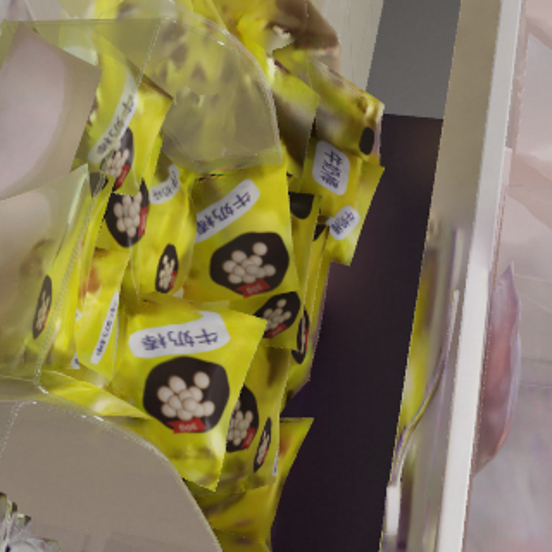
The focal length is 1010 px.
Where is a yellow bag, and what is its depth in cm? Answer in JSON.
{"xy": [235, 219], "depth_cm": 65.9}
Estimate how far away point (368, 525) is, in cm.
92.5
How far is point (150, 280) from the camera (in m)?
0.643
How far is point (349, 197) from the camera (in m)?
0.785
